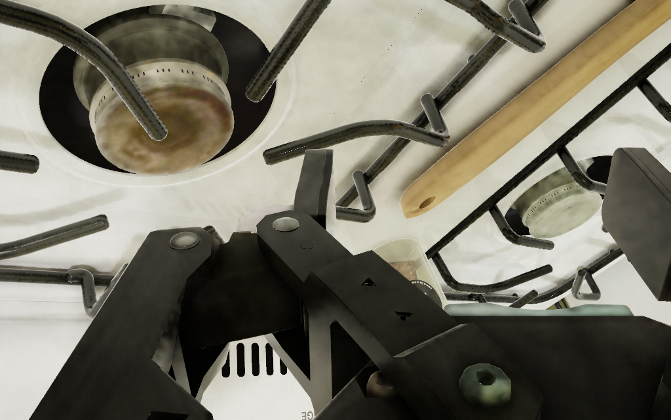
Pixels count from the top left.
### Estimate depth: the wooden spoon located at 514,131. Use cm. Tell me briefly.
About 31.8 centimetres.

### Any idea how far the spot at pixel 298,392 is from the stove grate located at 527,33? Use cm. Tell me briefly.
Just about 27.3 centimetres.

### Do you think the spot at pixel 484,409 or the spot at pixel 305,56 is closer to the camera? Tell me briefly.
The spot at pixel 484,409, it seems.

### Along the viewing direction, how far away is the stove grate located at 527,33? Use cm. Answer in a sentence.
Its depth is about 24.1 centimetres.

